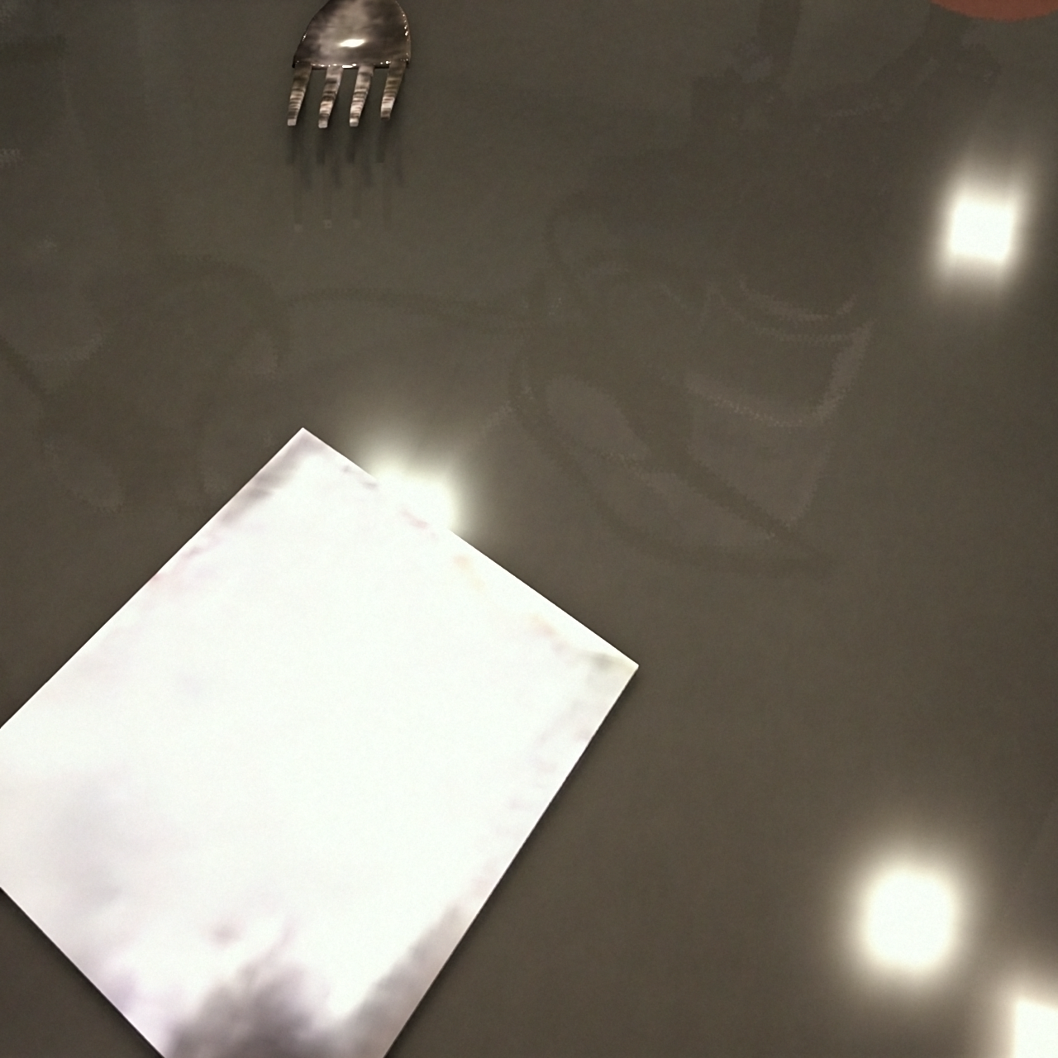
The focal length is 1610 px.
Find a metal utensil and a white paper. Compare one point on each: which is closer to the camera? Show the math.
Metal utensil: pixel (356, 37), depth: about 35.0 cm
White paper: pixel (202, 741), depth: about 21.1 cm
Compare the depths: 21.1 < 35.0
Closer: white paper
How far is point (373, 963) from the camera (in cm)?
18.9
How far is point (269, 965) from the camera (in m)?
0.19
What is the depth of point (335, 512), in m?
0.24
